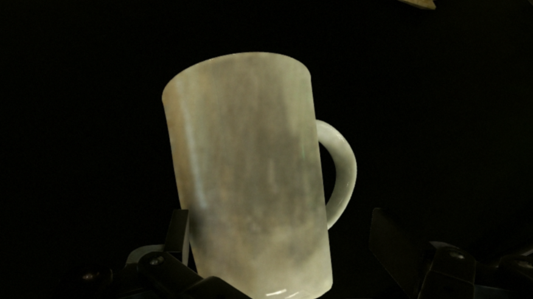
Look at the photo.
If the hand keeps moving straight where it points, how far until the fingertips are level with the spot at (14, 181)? 1.7 inches
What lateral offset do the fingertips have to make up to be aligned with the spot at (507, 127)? right: 7.4 inches
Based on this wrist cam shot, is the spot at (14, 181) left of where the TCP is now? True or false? true
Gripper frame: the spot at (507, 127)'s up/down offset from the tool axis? up: 1.0 inches
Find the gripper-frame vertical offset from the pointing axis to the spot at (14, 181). up: 0.2 inches
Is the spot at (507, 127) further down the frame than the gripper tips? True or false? false
